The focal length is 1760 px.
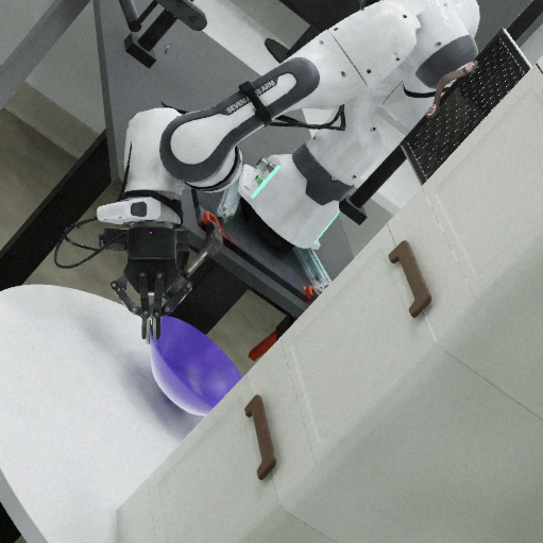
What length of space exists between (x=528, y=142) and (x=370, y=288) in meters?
0.264

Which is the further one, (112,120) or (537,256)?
(112,120)

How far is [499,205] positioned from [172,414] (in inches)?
33.54

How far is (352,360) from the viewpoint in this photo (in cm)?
204.8

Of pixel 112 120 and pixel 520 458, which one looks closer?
pixel 520 458

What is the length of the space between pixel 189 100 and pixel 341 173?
569mm

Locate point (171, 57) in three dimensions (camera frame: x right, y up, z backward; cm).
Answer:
(-20.7, 44.3, -366.2)

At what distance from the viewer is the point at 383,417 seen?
6.389 ft

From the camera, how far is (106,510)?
2.300m

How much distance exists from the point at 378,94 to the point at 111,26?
741 millimetres

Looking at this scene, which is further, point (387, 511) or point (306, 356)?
point (306, 356)

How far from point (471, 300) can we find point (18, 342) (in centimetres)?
81.7

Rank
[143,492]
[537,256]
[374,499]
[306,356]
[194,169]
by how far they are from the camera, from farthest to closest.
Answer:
[194,169] → [143,492] → [306,356] → [374,499] → [537,256]

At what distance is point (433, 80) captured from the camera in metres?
2.683

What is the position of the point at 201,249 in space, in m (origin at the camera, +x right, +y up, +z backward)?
(-0.117, 0.037, -2.939)

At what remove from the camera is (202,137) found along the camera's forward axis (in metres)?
2.550

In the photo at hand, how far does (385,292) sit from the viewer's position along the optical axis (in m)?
2.075

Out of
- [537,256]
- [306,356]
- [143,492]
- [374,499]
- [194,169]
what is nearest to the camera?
[537,256]

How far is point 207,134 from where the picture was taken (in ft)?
8.372

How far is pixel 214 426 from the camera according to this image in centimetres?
223.2

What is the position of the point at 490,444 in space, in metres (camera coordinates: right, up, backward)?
(0.247, -0.195, -1.986)

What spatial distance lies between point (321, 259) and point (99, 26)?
0.658 metres

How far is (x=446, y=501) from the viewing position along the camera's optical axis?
2.016 metres
